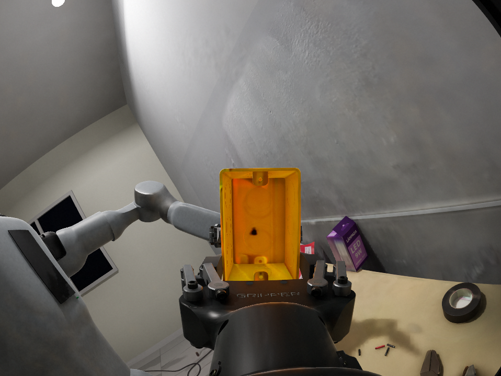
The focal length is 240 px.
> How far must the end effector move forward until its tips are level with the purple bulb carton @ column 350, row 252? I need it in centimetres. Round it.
About 28 cm, forward only.
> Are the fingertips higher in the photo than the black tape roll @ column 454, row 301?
Yes.
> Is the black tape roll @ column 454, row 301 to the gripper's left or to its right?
Hmm, right.
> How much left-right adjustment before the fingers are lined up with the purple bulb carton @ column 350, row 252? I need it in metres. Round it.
About 0.22 m to the right.
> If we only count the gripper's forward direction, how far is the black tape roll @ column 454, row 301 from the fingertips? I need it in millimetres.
Close to 20 mm.
